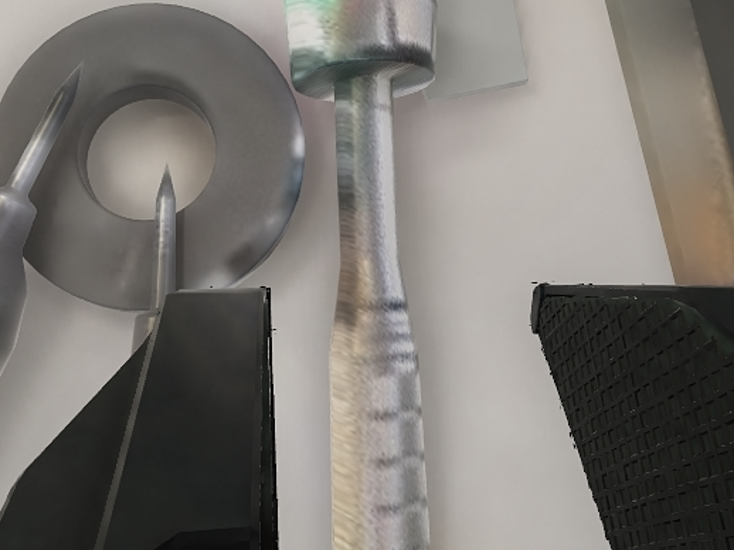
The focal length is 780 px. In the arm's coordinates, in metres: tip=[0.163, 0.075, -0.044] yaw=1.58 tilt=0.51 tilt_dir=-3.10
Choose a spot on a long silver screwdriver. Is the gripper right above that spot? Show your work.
Long silver screwdriver: at (374, 41)
Spot straight below the gripper: (365, 318)
Gap right in the picture ≈ 0.001 m
Gap up in the picture ≈ 0.038 m
Picture right, in the arm's axes = (cos(yaw), sin(yaw)) = (cos(1.58), sin(1.58)) = (-0.009, 1.000)
Picture up, in the arm's axes = (-sin(yaw), cos(yaw)) = (-1.000, -0.009)
Move = gap right * picture right + gap up * picture up = 0.001 * (-0.009, 1.000) + 0.038 * (-1.000, -0.009) = (-0.038, 0.001) m
Target = tip + move = (0.163, 0.075) + (-0.038, 0.001) = (0.125, 0.076) m
Length of the move = sqrt((-0.038)^2 + 0.001^2) = 0.038 m
Lined up (within 0.02 m)? 0.038 >= 0.02, so no
